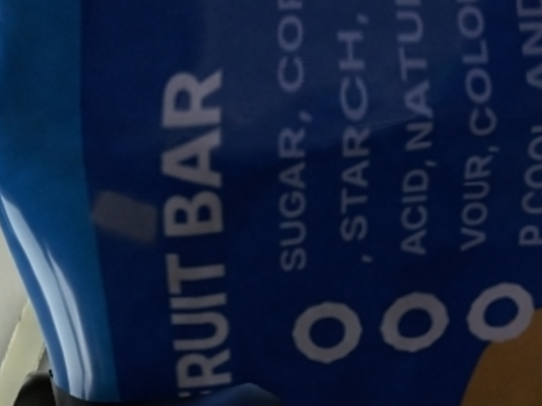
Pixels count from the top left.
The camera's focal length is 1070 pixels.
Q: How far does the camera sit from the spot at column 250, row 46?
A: 6.8 cm
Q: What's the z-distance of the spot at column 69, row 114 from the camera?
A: 6.7 cm
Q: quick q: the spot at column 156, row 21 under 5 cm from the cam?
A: no
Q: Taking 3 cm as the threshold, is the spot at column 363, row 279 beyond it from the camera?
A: yes
